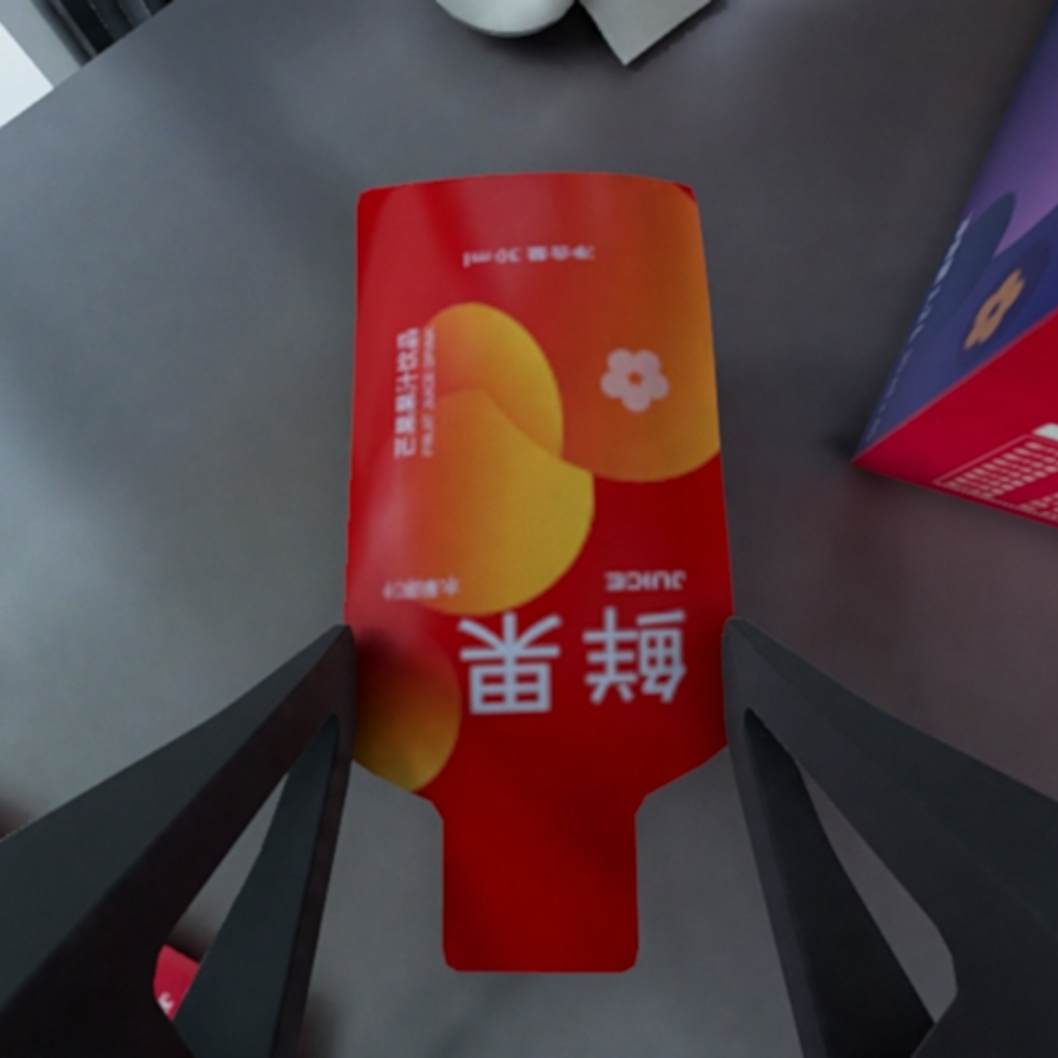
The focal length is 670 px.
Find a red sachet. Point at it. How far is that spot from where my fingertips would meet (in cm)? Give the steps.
Where the fingertips would meet: at (538, 649), depth ≈ 11.6 cm
Red sachet: at (597, 443), depth ≈ 11.6 cm
Forward = object depth − fingertip depth = 11.6 − 11.6 = 0.0 cm
Right of the fingertips ≈ 1.0 cm
Down from the fingertips ≈ -3.5 cm
Total distance = √(forward² + right² + down²) = √(0.0² + 1.0² + (-3.5)²) = 3.6 cm
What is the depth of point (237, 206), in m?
0.197
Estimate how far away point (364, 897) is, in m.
0.159
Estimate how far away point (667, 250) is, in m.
0.127
